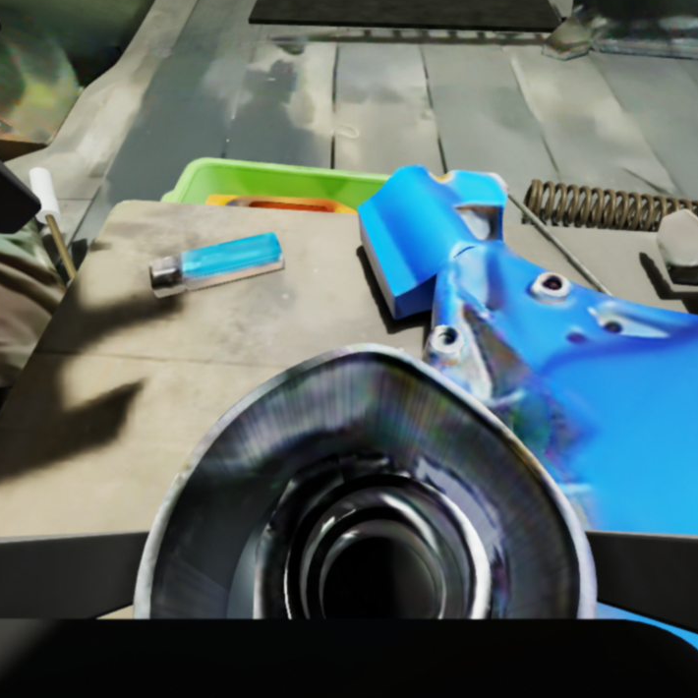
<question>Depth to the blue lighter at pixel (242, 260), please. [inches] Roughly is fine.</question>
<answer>Around 10 inches</answer>
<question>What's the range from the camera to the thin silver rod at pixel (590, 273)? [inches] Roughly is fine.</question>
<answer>Around 10 inches</answer>
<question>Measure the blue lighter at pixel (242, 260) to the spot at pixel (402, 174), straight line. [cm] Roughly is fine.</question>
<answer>Around 10 centimeters</answer>
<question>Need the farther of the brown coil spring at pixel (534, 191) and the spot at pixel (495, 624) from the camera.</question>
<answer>The brown coil spring at pixel (534, 191)</answer>
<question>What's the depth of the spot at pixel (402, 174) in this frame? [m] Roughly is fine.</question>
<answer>Around 0.24 meters</answer>
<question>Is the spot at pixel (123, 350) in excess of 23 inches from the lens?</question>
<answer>No</answer>
